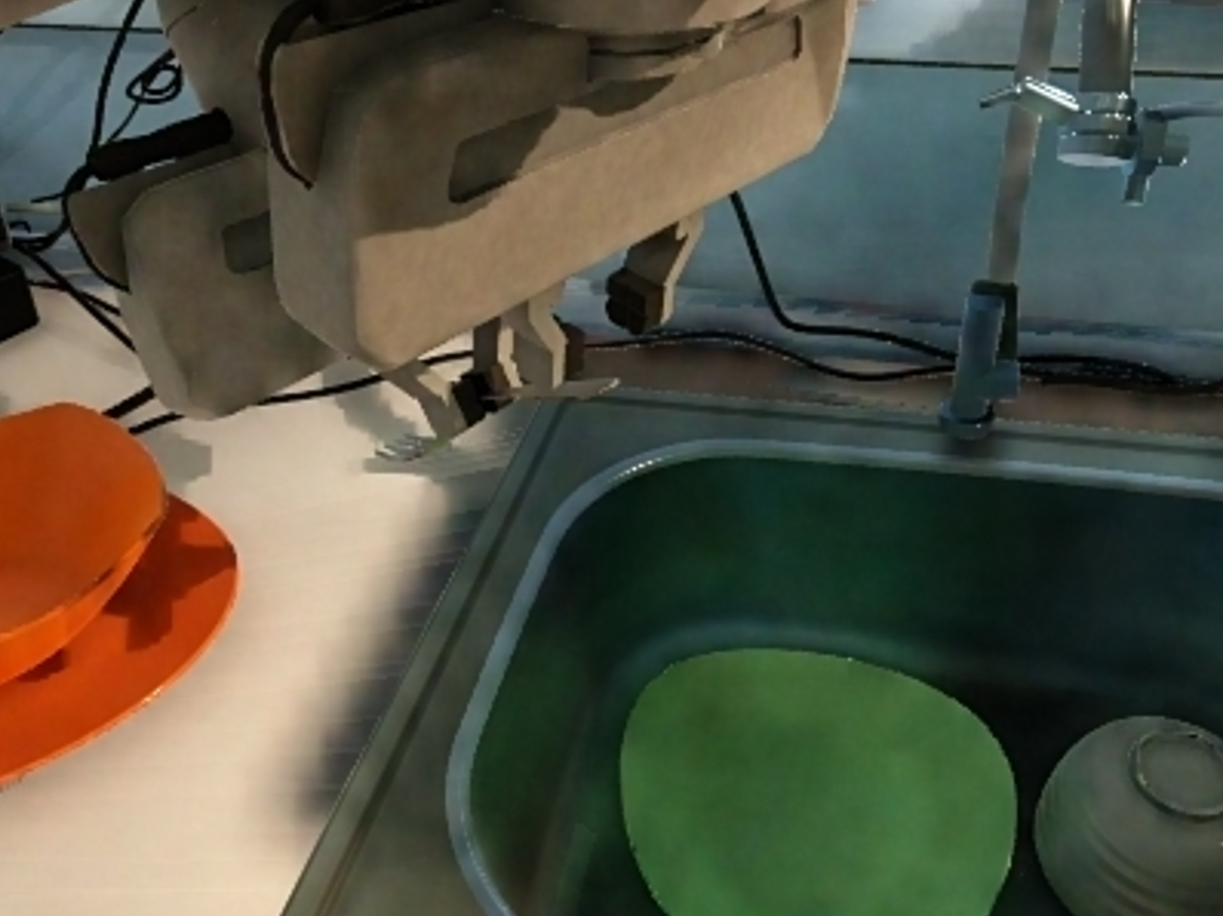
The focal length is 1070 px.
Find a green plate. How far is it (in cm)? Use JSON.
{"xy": [791, 859], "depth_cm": 60.9}
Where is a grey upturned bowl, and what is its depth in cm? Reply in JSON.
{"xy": [1150, 846], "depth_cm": 55.5}
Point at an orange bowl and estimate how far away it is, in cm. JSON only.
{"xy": [1, 560], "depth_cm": 55.3}
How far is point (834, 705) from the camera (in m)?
0.693
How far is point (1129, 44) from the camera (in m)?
0.390
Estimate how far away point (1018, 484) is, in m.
0.644
